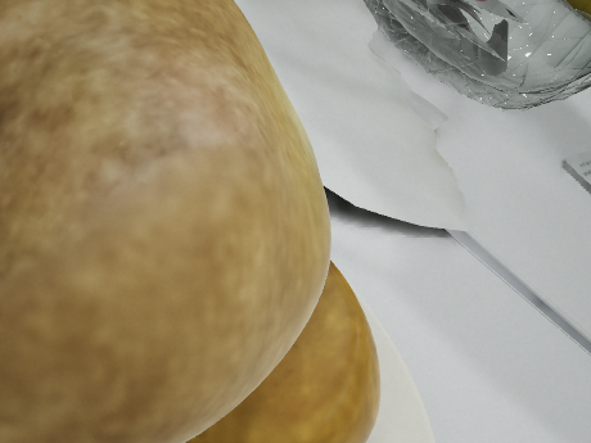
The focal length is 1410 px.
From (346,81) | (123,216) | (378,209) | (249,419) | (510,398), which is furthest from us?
(346,81)

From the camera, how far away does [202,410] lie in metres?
0.210

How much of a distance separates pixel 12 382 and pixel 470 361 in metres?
0.198

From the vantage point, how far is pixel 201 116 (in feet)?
0.689

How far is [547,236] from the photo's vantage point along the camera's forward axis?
477 millimetres

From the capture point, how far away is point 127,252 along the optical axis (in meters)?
0.196

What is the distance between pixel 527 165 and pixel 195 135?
12.97 inches

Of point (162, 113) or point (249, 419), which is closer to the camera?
point (162, 113)

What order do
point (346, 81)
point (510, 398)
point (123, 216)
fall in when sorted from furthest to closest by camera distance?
point (346, 81)
point (510, 398)
point (123, 216)

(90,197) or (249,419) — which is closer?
(90,197)

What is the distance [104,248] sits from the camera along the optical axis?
196 millimetres

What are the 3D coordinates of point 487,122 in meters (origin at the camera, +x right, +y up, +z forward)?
(0.072, 0.037, 0.531)

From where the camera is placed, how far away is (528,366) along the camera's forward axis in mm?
391

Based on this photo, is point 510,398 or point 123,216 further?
point 510,398

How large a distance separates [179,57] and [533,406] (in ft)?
0.627

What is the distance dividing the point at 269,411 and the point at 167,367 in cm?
6.8

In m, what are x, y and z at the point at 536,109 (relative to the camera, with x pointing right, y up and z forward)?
(0.099, 0.046, 0.581)

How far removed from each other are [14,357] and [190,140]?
0.040m

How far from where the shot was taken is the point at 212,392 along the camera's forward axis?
0.209 metres

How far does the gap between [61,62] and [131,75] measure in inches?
0.43

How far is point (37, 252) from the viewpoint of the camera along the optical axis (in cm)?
19.5

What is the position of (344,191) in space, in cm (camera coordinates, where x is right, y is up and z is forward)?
(1.4, 0.8, 38.8)

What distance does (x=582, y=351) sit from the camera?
0.421 meters
